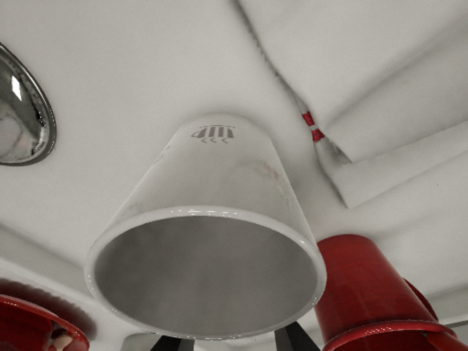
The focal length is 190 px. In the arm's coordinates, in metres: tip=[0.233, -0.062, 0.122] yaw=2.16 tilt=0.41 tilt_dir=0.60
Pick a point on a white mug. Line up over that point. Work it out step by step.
White mug: at (214, 224)
Spot straight below the gripper: (234, 228)
Error right in the image ≈ -0.015 m
Error up in the image ≈ 0.034 m
Image right, in the arm's axes = (cos(yaw), sin(yaw)) = (cos(2.16), sin(2.16)) = (-0.556, 0.831)
Image up, in the arm's axes = (-sin(yaw), cos(yaw)) = (-0.831, -0.556)
Move = error right · image right + error up · image up = -0.015 · (-0.556, 0.831) + 0.034 · (-0.831, -0.556) = (-0.020, -0.031) m
Goal = tip + move = (0.233, -0.062) + (-0.020, -0.031) = (0.213, -0.093) m
Distance to move = √((-0.020)² + (-0.031)²) = 0.037 m
Lined up before the move (within 0.02 m)? 0.037 ≥ 0.02, so no
